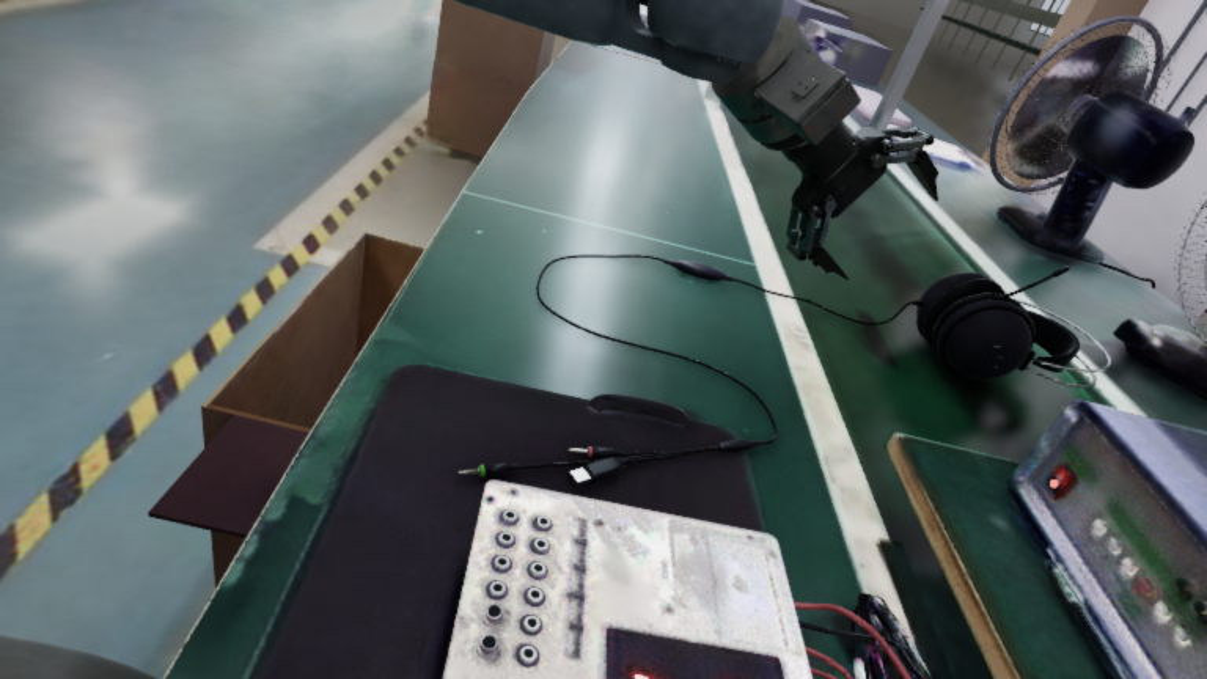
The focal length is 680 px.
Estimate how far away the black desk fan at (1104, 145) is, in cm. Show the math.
Actual span ~ 29.1 cm
Edges: (1023, 77), (1153, 186)
Span in the image = sqrt((1153 - 1023)**2 + (186 - 77)**2) = 170 px
Depth = focal length * actual span / span in the image = 680 * 29.1 / 170 = 116.4 cm
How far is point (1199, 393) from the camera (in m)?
0.916
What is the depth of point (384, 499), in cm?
43.2
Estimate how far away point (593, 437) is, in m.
0.533
